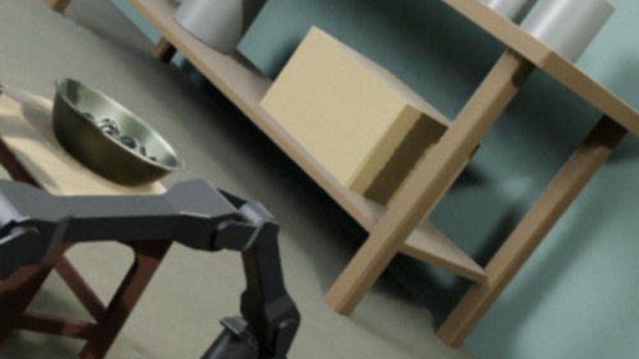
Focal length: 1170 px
The nearer to the camera, of the surface at <125, 220> and the surface at <79, 130>, is the surface at <125, 220>.
In this photo, of the surface at <362, 222> and the metal bowl seen at <123, 163>, the one closer to the camera is the metal bowl seen at <123, 163>.
The surface at <461, 154> has a depth from the camera of 2.66m.
The distance from the camera to the surface at <535, 198> comes out to 3.23m.
